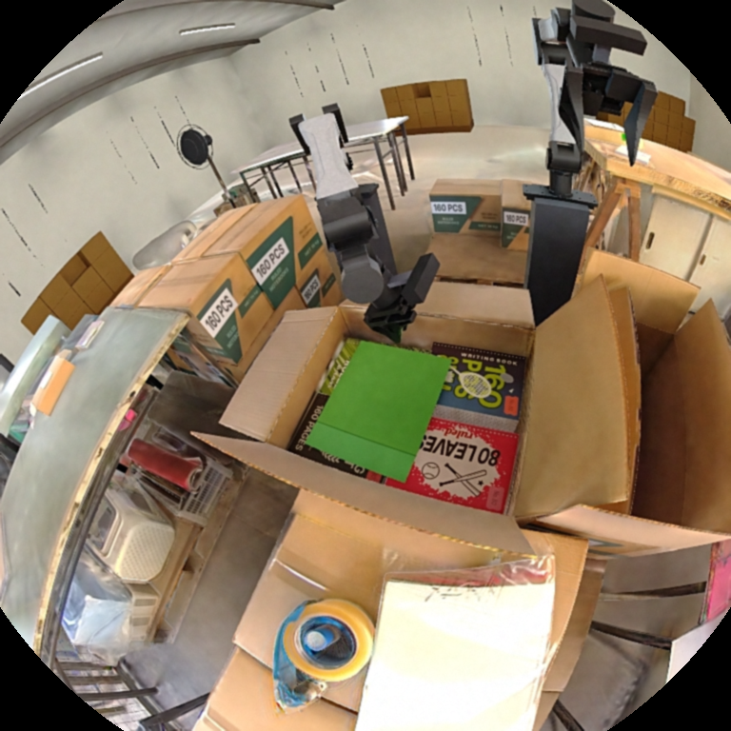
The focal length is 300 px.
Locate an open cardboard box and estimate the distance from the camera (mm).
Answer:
(272, 393), 574 mm

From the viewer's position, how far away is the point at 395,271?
3.572ft

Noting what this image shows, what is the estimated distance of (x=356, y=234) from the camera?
42.2 cm

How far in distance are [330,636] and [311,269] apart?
4.369 feet

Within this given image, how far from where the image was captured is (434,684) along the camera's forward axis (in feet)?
0.654

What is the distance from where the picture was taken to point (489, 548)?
0.201 metres

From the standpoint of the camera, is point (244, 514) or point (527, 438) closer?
point (527, 438)

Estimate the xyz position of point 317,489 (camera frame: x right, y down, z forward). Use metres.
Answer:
(-0.047, 0.122, 0.278)

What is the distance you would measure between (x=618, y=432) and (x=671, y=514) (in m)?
0.269

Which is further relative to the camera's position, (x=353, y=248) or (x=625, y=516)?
(x=353, y=248)

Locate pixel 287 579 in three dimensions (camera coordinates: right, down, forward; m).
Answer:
(-0.111, 0.306, 0.348)

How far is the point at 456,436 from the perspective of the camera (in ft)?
1.620

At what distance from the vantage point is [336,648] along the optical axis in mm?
270

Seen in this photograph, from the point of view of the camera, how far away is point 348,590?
324mm

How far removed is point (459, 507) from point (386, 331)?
1.111ft

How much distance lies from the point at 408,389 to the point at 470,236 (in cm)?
153.0

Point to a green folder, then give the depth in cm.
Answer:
[406,385], 57.5 cm

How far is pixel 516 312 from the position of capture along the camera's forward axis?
539mm

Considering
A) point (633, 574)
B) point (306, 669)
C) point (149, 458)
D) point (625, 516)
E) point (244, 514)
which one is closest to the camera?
point (625, 516)
